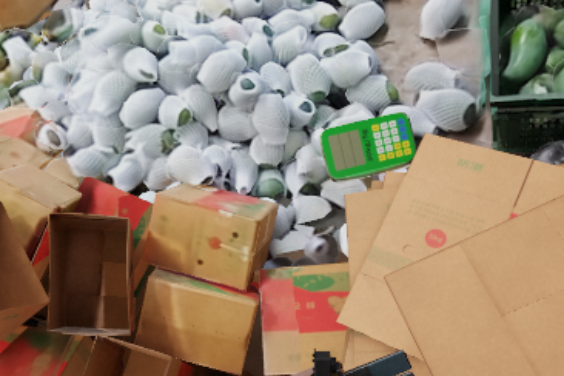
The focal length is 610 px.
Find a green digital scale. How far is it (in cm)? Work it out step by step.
Position in the image: (347, 151)
Endpoints: (325, 163), (415, 142)
Apparent size = sqrt((415 - 325)**2 + (163 - 142)**2) = 92 px
Physical size ~ 24.3 cm
Distance from the camera = focal length * physical size / apparent size = 610 * 24.3 / 92 = 161.1 cm
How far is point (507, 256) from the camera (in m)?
0.713
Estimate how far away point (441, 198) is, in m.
1.094
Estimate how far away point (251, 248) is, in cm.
164.2
